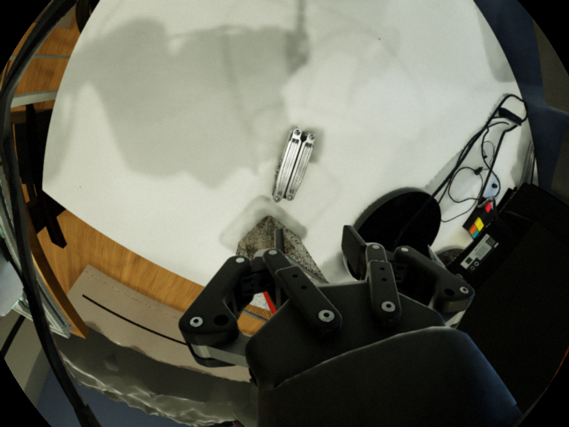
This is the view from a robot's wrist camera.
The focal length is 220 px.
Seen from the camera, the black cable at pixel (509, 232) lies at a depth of 7.9 inches.
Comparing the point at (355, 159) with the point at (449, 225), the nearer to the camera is the point at (355, 159).
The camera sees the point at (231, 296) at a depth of 3.8 inches.
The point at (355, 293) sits 3.5 inches from the camera.
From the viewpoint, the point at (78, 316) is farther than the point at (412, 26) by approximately 6.7 inches.
